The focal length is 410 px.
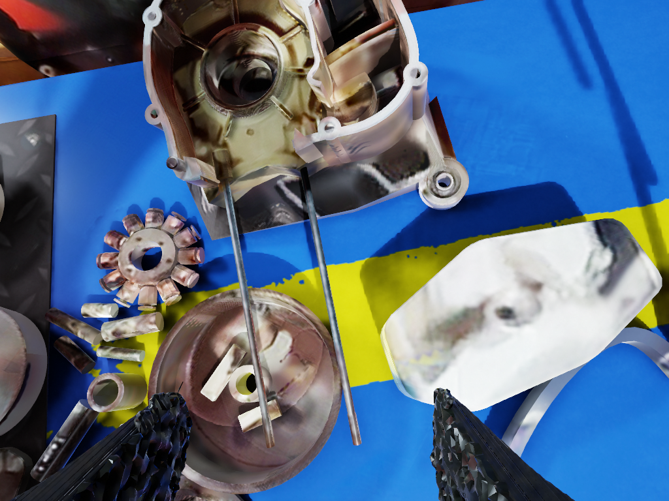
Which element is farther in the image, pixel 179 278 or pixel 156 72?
pixel 179 278

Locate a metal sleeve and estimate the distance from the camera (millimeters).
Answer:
(130, 390), 306 millimeters

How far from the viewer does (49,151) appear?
1.311 feet

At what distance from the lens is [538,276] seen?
29.6 centimetres

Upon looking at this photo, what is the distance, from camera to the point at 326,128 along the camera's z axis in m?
0.261

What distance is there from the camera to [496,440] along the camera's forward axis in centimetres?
7.9

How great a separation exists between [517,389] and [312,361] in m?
0.149

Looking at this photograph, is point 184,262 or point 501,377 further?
point 184,262

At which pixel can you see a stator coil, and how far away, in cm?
(178, 254), 34.9 cm

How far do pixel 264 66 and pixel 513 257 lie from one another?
23.8cm

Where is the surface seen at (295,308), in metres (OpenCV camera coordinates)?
(-0.029, 0.043, 0.310)

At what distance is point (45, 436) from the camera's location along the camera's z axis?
32.3 cm

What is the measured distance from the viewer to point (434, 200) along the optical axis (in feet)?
1.124

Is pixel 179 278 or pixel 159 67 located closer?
pixel 159 67

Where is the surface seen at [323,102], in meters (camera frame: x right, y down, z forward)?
(-0.007, -0.103, 0.287)

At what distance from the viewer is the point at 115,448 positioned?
77 mm

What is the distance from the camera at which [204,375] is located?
0.328m

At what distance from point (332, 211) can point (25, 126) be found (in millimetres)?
322

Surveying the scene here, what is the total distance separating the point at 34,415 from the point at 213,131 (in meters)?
0.265
